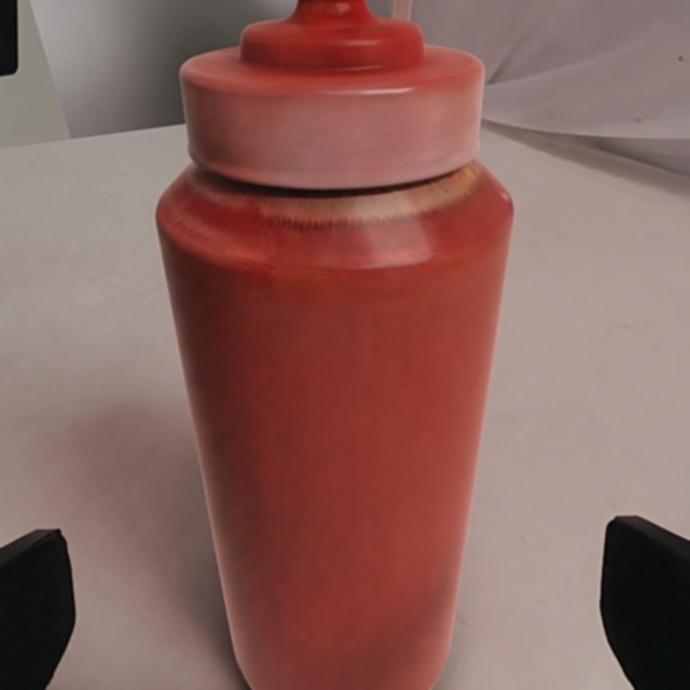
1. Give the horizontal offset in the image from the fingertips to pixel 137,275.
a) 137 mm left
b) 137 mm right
a
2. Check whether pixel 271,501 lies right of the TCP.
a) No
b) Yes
a
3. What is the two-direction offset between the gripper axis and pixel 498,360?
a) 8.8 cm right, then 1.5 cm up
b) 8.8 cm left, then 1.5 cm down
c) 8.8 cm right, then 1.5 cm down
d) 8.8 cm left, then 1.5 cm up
c
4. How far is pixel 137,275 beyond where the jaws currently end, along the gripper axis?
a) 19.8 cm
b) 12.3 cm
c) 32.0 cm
c
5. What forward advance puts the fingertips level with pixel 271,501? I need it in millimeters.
10 mm
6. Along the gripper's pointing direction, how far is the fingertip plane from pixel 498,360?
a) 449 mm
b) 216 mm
b
